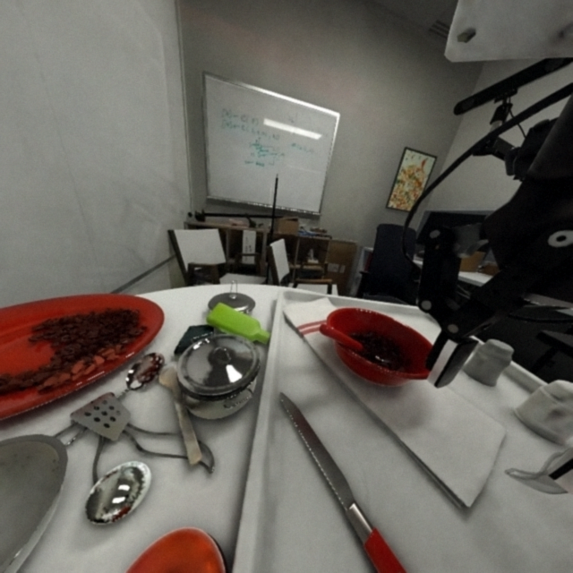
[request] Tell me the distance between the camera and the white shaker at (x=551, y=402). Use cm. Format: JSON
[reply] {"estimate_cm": 20.9}
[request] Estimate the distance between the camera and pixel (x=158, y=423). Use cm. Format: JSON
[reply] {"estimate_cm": 17.9}
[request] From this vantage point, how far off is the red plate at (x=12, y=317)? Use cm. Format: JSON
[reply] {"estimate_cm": 26.4}
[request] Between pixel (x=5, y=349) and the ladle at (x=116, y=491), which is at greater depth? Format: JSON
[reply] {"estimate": "pixel (x=5, y=349)"}
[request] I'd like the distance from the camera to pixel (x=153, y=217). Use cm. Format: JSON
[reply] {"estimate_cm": 98.7}
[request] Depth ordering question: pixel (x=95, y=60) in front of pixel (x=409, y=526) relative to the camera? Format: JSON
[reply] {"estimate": false}
